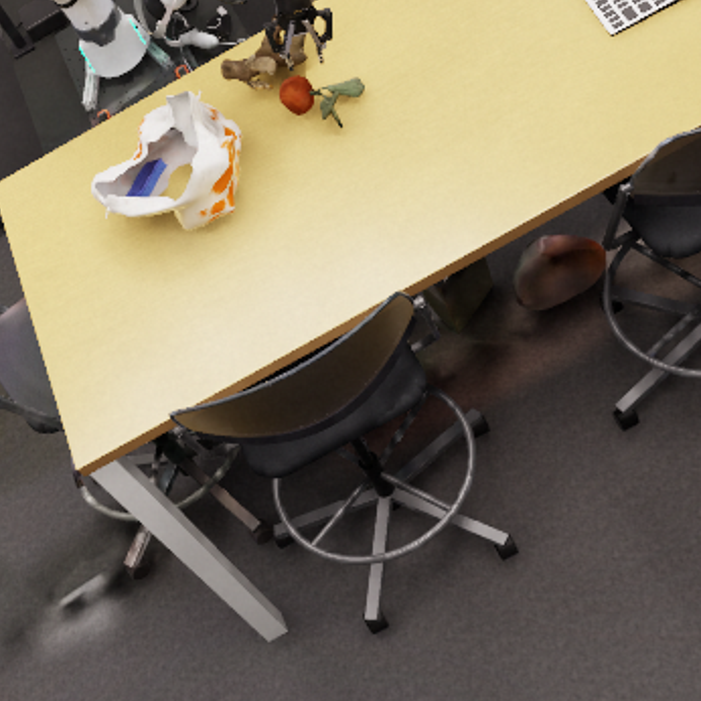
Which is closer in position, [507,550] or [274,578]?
[507,550]

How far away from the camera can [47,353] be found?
2286 millimetres

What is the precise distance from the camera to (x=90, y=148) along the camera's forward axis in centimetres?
262.5

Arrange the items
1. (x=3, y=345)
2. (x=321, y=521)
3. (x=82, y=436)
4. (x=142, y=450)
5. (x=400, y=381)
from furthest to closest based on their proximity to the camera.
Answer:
(x=142, y=450)
(x=321, y=521)
(x=3, y=345)
(x=400, y=381)
(x=82, y=436)

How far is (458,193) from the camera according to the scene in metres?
2.173

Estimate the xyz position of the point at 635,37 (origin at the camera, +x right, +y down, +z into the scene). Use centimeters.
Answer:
(56.8, -62.4, 225.8)

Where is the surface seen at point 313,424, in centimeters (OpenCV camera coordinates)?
(-7.1, 14.0, 208.4)

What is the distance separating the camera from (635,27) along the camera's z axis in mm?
2274

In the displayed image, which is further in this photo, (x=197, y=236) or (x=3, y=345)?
(x=3, y=345)

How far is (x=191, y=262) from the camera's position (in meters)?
2.302

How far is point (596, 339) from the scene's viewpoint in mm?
3088

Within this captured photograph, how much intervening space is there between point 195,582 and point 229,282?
3.695 feet

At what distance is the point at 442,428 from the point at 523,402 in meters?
0.233

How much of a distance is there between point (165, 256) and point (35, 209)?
42.9 centimetres

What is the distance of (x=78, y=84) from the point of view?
113.52 inches

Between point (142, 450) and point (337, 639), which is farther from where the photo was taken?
point (142, 450)

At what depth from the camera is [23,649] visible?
306.5cm

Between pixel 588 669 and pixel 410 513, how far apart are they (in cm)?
63.1

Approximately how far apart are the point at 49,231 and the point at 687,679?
1771 mm

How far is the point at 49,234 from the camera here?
2.499m

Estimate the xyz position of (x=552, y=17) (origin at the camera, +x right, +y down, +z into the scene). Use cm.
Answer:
(42.2, -69.8, 236.9)

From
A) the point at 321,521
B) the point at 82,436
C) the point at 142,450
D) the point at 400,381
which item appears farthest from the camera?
the point at 142,450

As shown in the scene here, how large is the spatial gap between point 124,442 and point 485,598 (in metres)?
1.107
